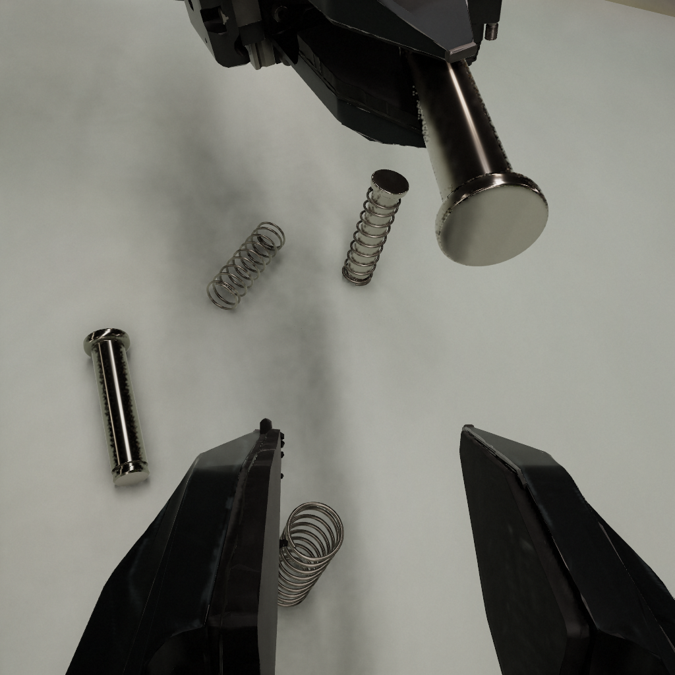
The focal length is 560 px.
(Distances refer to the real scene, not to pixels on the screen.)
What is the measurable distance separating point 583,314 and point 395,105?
0.23m

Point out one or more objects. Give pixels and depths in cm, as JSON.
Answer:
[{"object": "metal pin", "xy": [458, 130], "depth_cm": 9.2}, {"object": "metal coil spring", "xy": [275, 249], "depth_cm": 26.9}]

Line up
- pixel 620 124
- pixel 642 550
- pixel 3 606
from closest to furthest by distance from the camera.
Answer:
pixel 3 606
pixel 642 550
pixel 620 124

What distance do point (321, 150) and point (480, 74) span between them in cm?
20.7

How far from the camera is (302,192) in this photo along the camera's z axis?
1.048ft

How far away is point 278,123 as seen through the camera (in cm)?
35.7

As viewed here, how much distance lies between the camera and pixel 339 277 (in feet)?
0.93

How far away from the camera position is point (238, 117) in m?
0.35

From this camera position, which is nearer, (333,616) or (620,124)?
(333,616)

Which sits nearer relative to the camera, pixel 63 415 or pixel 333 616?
pixel 333 616

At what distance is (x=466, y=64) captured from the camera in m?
0.11

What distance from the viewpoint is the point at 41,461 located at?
7.63 inches

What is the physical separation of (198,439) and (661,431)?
214mm

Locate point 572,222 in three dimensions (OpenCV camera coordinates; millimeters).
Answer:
(152, -74, 363)

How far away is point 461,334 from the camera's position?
0.911ft

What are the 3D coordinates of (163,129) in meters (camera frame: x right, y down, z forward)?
(-0.101, -0.120, 0.326)

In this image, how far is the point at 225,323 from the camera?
0.817ft

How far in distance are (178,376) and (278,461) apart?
14.2cm
